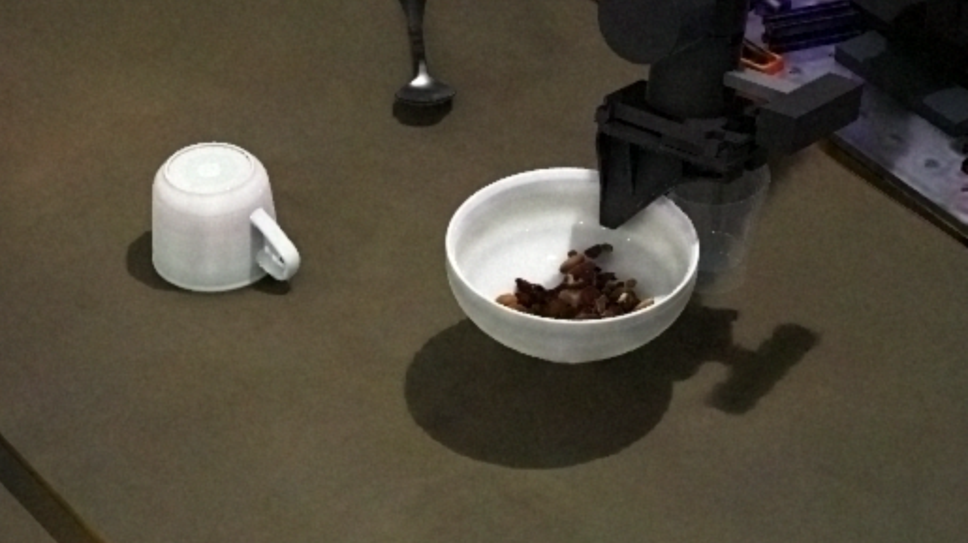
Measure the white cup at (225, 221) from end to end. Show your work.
True size ≈ 10.4 cm
Edge pixels: (225, 143), (225, 291)
Size in the image = 291 − 143 = 148 px
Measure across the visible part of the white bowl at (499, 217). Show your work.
True size ≈ 16.5 cm
Edge pixels: (445, 264), (696, 264)
Size in the image = 696 − 445 = 251 px
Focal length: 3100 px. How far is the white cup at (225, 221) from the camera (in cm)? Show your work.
Distance from the camera = focal length × true size / size in the image = 3100 × 10.4 / 148 = 217.8 cm
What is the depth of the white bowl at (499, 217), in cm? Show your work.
Distance from the camera = focal length × true size / size in the image = 3100 × 16.5 / 251 = 203.8 cm
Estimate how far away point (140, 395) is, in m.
2.053
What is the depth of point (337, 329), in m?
2.102
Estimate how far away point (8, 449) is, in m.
2.015
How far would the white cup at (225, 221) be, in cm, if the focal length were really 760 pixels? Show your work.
Distance from the camera = focal length × true size / size in the image = 760 × 10.4 / 148 = 53.4 cm
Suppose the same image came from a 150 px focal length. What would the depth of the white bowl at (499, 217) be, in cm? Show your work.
Distance from the camera = focal length × true size / size in the image = 150 × 16.5 / 251 = 9.9 cm
